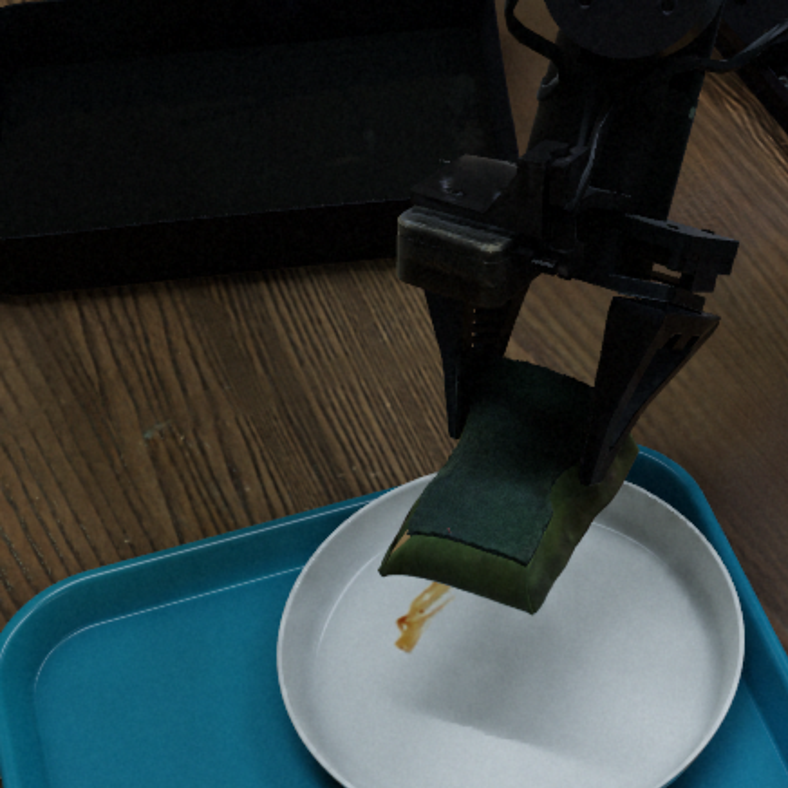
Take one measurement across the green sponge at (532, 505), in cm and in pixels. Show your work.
Physical size ≈ 5.8 cm
Edge pixels: (448, 459), (584, 534)
Size in pixels = √((584 - 448)² + (534 - 459)²) = 155 px
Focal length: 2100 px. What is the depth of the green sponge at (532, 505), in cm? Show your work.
Distance = focal length · physical size / size in pixels = 2100 · 5.8 / 155 = 78.6 cm
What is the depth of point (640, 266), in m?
0.784
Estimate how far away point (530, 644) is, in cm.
84.5
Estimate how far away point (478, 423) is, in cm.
78.6
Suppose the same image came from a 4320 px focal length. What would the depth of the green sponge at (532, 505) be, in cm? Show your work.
Distance = focal length · physical size / size in pixels = 4320 · 5.8 / 155 = 161.7 cm
